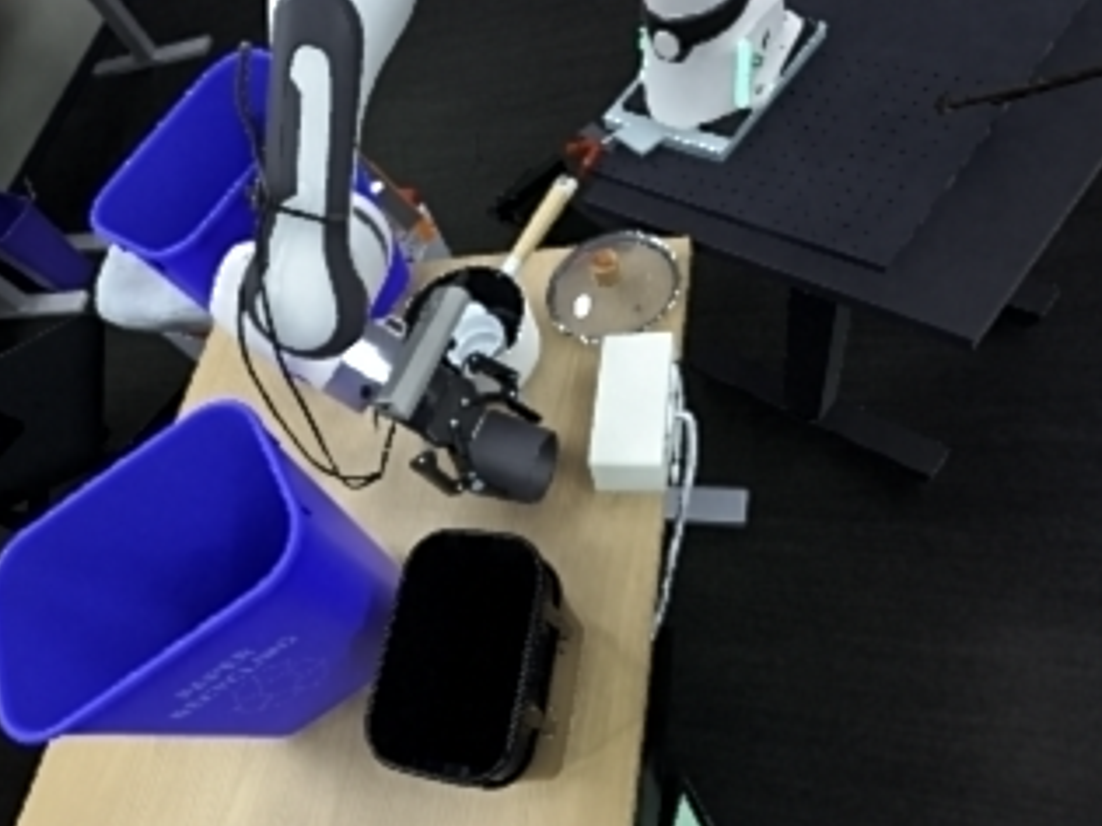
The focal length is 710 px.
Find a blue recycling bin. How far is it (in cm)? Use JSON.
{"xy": [197, 610], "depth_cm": 79.9}
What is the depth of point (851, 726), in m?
1.257
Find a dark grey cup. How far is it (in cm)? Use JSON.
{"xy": [512, 446], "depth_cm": 75.3}
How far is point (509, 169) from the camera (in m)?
2.130
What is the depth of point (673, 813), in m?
1.239
